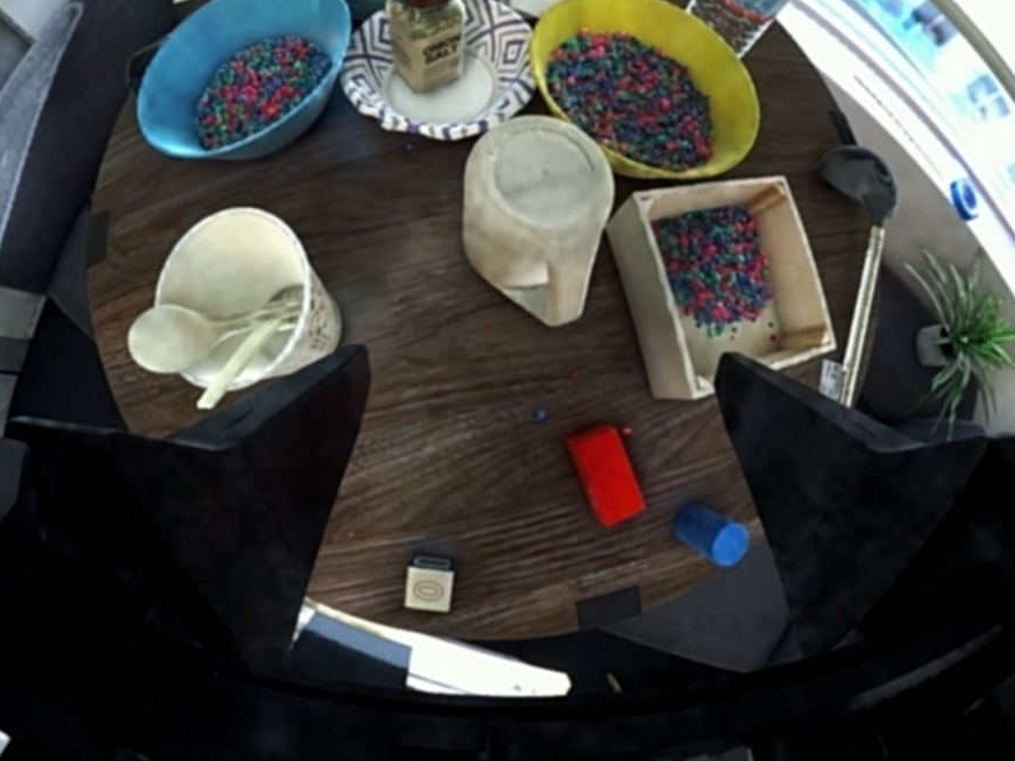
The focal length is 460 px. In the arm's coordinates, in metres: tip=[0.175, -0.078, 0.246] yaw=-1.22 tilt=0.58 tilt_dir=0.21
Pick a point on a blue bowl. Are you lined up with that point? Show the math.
Blue bowl: at (208, 106)
Spot straight below the gripper: (491, 383)
Error right in the image: about -0.244 m
Error up in the image: about 0.220 m
Image right, in the arm's axes = (cos(yaw), sin(yaw)) = (cos(-1.22), sin(-1.22)) = (0.344, -0.939)
Image up, in the arm's axes = (-sin(yaw), cos(yaw)) = (0.939, 0.344)
Move = error right * image right + error up * image up = -0.244 * (0.344, -0.939) + 0.220 * (0.939, 0.344) = (0.123, 0.305) m
Target = tip + move = (0.175, -0.078) + (0.123, 0.305) = (0.298, 0.227) m
Length of the move = sqrt(0.123^2 + 0.305^2) = 0.329 m
Lined up (within 0.02 m)? 0.329 >= 0.02, so no
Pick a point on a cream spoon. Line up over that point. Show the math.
Cream spoon: at (168, 347)
Spot straight below the gripper: (491, 383)
Error right in the image: about -0.159 m
Error up in the image: about 0.009 m
Image right, in the arm's axes = (cos(yaw), sin(yaw)) = (cos(-1.22), sin(-1.22)) = (0.344, -0.939)
Image up, in the arm's axes = (-sin(yaw), cos(yaw)) = (0.939, 0.344)
Move = error right * image right + error up * image up = -0.159 * (0.344, -0.939) + 0.009 * (0.939, 0.344) = (-0.046, 0.152) m
Target = tip + move = (0.175, -0.078) + (-0.046, 0.152) = (0.129, 0.074) m
Length of the move = sqrt((-0.046)^2 + 0.152^2) = 0.159 m
Lined up before the move (within 0.02 m)? 0.159 >= 0.02, so no
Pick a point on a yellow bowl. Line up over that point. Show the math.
Yellow bowl: at (657, 71)
Spot straight below the gripper: (491, 383)
Error right in the image: about 0.129 m
Error up in the image: about 0.262 m
Image right, in the arm's axes = (cos(yaw), sin(yaw)) = (cos(-1.22), sin(-1.22)) = (0.344, -0.939)
Image up, in the arm's axes = (-sin(yaw), cos(yaw)) = (0.939, 0.344)
Move = error right * image right + error up * image up = 0.129 * (0.344, -0.939) + 0.262 * (0.939, 0.344) = (0.290, -0.031) m
Target = tip + move = (0.175, -0.078) + (0.290, -0.031) = (0.465, -0.109) m
Length of the move = sqrt(0.290^2 + (-0.031)^2) = 0.292 m
Lined up before the move (within 0.02 m)? 0.292 >= 0.02, so no
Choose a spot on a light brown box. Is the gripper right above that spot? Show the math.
Light brown box: at (723, 238)
Spot straight below the gripper: (491, 383)
Error right in the image: about 0.173 m
Error up in the image: about 0.115 m
Image right, in the arm's axes = (cos(yaw), sin(yaw)) = (cos(-1.22), sin(-1.22)) = (0.344, -0.939)
Image up, in the arm's axes = (-sin(yaw), cos(yaw)) = (0.939, 0.344)
Move = error right * image right + error up * image up = 0.173 * (0.344, -0.939) + 0.115 * (0.939, 0.344) = (0.167, -0.123) m
Target = tip + move = (0.175, -0.078) + (0.167, -0.123) = (0.342, -0.201) m
Length of the move = sqrt(0.167^2 + (-0.123)^2) = 0.207 m
Lined up (within 0.02 m)? 0.207 >= 0.02, so no
